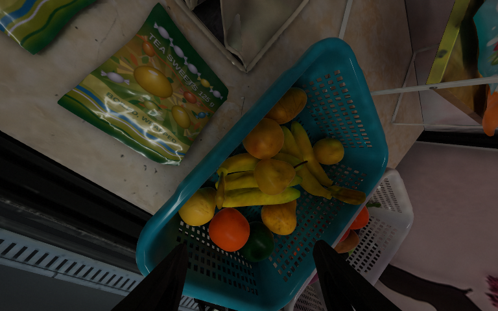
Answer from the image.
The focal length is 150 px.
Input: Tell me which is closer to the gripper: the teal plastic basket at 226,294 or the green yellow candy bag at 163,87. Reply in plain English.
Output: The closer one is the teal plastic basket.
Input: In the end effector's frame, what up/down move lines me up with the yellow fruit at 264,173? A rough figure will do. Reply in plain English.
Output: The up/down move of the end effector in its own frame that lines it up with the yellow fruit at 264,173 is 2 cm down.
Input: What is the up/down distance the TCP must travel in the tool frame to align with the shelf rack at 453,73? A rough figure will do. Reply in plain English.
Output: Moving 10 cm up aligns it.
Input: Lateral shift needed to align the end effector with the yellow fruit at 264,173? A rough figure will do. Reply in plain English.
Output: 2 cm to the right to line up with the yellow fruit at 264,173.
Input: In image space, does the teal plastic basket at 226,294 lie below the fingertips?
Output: Yes.
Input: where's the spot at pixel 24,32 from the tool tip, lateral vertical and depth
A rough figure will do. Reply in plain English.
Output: 22 cm to the left, 14 cm up and 13 cm forward in the hand's frame.
